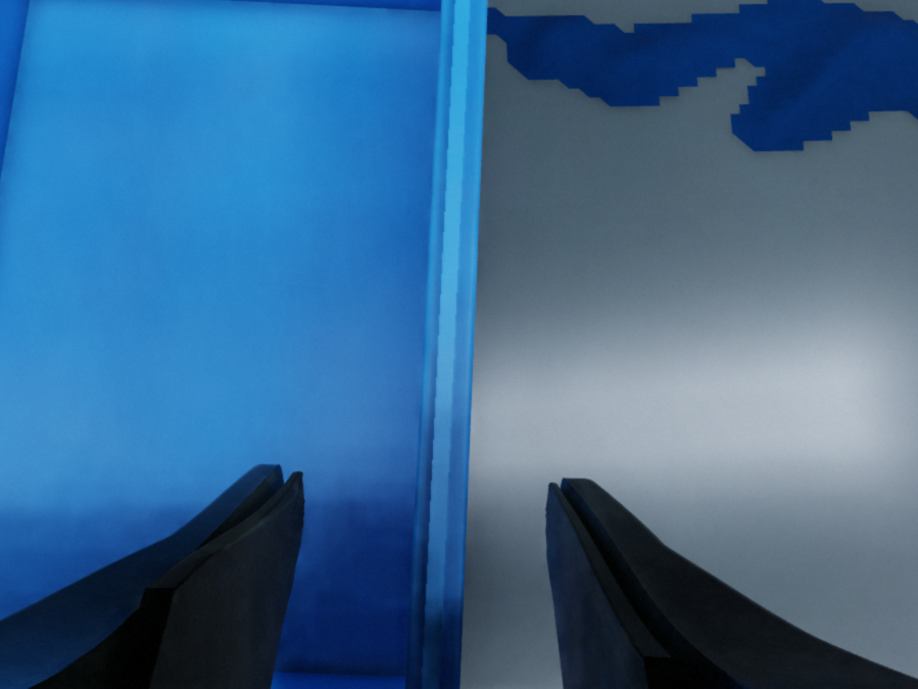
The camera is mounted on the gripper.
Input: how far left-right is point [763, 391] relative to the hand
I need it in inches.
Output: right 3.5 inches
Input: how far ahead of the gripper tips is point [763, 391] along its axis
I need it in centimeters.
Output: 7.1 centimeters
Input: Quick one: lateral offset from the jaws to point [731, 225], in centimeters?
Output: right 8.2 centimeters
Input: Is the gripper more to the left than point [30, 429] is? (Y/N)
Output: N
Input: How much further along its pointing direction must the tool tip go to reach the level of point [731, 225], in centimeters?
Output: 11.1 centimeters
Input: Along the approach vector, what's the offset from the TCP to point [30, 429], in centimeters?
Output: 5.8 centimeters
